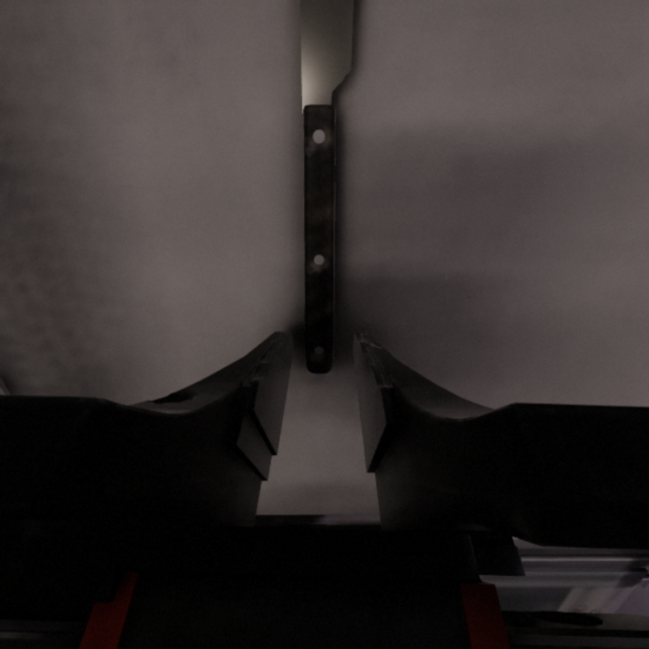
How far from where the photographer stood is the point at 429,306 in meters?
0.147

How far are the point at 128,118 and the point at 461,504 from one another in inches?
6.21

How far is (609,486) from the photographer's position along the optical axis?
0.093ft

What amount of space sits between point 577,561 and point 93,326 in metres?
0.377

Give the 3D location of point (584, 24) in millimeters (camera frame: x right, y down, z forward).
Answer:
(87, -100, 100)

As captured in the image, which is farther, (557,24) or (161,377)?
(161,377)

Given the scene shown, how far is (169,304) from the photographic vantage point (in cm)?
14.9

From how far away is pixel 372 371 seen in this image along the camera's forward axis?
0.314 feet

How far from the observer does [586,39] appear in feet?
0.334

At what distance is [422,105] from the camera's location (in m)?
0.111

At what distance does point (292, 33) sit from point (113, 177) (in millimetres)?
88

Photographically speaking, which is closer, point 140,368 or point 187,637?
point 187,637

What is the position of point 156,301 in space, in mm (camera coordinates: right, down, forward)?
(-83, -11, 148)

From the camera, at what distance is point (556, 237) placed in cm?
13.1

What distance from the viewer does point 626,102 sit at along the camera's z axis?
10.9 centimetres

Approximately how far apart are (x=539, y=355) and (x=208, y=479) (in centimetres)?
16.7

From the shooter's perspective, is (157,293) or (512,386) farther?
(512,386)
